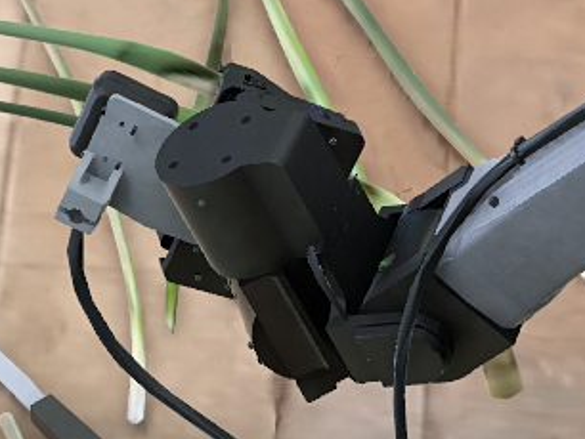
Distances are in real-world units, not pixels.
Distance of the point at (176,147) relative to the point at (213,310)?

0.38 metres

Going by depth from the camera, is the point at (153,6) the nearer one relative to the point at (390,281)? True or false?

False

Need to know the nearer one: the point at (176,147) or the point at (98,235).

The point at (176,147)

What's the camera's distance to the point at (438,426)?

2.51 metres

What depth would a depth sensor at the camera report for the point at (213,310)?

2.57 metres

